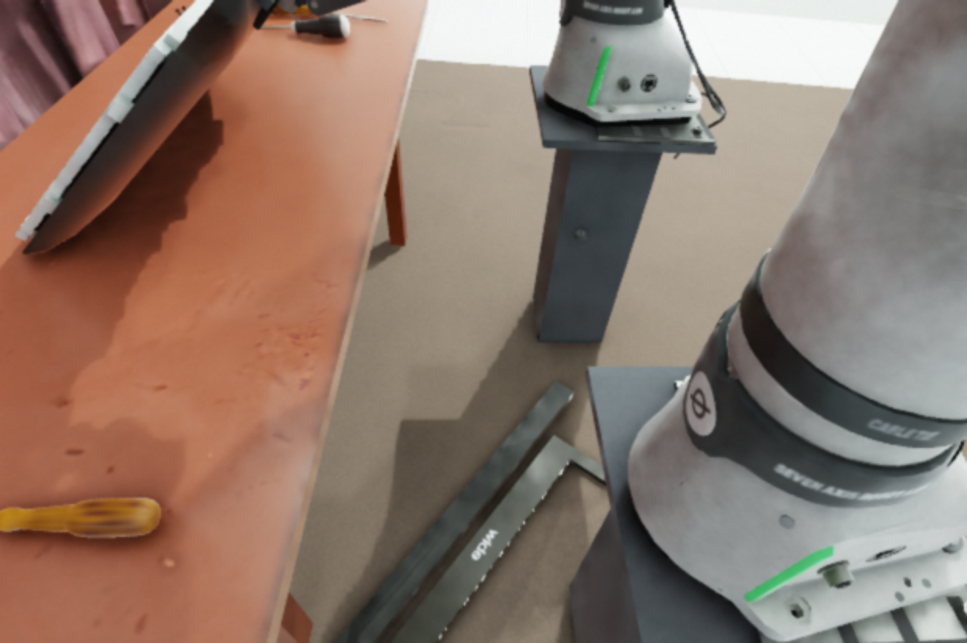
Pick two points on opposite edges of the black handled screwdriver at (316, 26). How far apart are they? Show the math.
True size ≈ 12.6 cm
Edge pixels: (273, 26), (349, 26)
Apparent size = 349 - 273 = 76 px
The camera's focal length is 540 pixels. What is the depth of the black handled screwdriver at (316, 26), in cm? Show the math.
Distance = focal length × true size / apparent size = 540 × 12.6 / 76 = 89.5 cm
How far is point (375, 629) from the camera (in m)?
0.729
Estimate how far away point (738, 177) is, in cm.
158.1
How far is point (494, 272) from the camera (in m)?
1.241
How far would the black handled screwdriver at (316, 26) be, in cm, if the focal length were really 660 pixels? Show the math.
Distance = focal length × true size / apparent size = 660 × 12.6 / 76 = 109.4 cm
